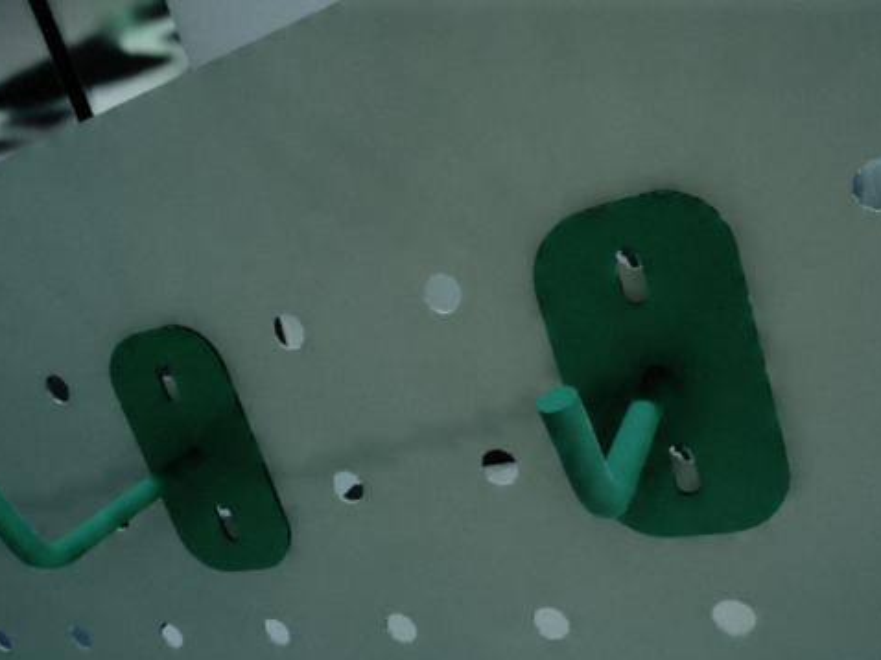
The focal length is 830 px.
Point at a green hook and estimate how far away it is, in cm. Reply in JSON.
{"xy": [710, 395], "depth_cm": 10.0}
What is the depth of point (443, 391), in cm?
11.5
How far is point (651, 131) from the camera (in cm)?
9.3
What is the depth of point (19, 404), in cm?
15.2
